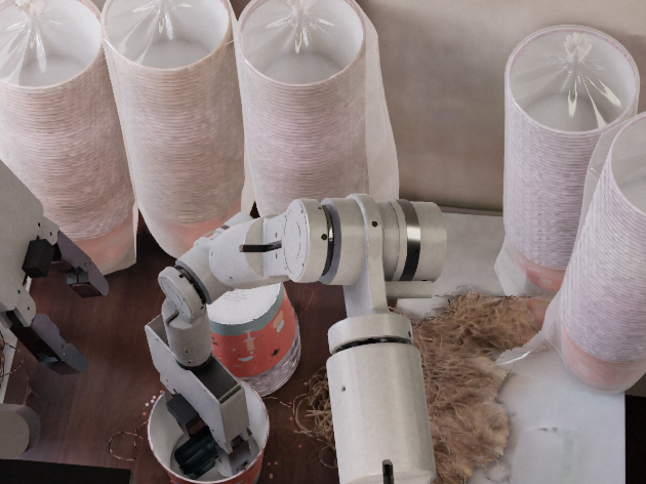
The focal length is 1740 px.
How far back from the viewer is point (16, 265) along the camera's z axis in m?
2.06

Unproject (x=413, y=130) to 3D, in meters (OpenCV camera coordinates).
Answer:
(0.132, -0.162, 2.537)

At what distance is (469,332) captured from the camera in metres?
2.54

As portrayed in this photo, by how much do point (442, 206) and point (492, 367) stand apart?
0.30m

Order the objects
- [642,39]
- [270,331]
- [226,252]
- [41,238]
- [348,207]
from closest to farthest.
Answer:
[348,207] < [226,252] < [41,238] < [642,39] < [270,331]

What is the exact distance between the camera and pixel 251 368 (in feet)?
8.08

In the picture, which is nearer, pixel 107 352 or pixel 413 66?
pixel 413 66

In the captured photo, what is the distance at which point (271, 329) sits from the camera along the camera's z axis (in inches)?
95.13

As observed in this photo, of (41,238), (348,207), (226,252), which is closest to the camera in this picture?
(348,207)

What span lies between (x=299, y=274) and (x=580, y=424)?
35.36 inches

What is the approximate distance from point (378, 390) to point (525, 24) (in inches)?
30.48

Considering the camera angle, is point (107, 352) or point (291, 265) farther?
point (107, 352)

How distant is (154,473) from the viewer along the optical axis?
2482 millimetres

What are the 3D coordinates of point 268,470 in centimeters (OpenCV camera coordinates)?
(-7.8, 32.5, 248.0)

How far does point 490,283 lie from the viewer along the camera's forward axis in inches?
103.17

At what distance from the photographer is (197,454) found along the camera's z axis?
2403 millimetres

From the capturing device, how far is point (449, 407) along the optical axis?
2482 millimetres

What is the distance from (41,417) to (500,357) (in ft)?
2.22

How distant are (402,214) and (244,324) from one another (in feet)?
2.18

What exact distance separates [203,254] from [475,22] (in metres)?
0.53

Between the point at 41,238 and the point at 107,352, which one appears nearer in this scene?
the point at 41,238

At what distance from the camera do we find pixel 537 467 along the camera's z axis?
2.47 m

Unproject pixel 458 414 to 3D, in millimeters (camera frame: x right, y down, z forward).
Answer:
(194, 246, 2481)
